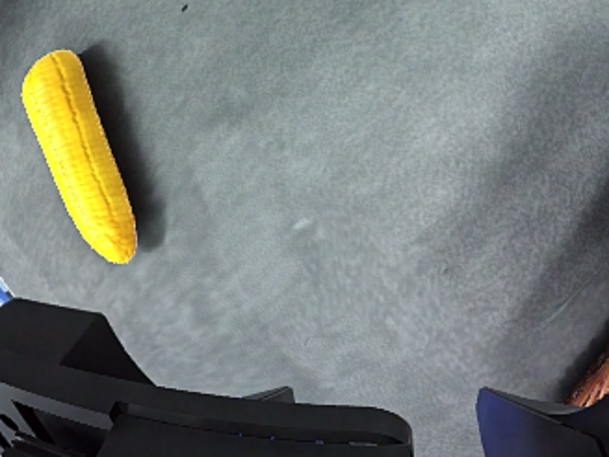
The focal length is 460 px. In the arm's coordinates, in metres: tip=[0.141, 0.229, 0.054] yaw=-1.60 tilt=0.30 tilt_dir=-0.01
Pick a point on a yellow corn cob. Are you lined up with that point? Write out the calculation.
Yellow corn cob: pixel (71, 97)
Where the gripper would land: (387, 298)
Error right in the image ≈ -0.176 m
Error up in the image ≈ 0.115 m
Image right, in the arm's axes = (cos(yaw), sin(yaw)) = (cos(-1.60), sin(-1.60)) = (-0.029, -1.000)
Image up, in the arm's axes = (-sin(yaw), cos(yaw)) = (1.000, -0.029)
Move = error right * image right + error up * image up = -0.176 * (-0.029, -1.000) + 0.115 * (1.000, -0.029) = (0.120, 0.173) m
Goal = tip + move = (0.141, 0.229) + (0.120, 0.173) = (0.261, 0.402) m
Length of the move = sqrt(0.120^2 + 0.173^2) = 0.211 m
Lined up (within 0.02 m)? 0.211 >= 0.02, so no
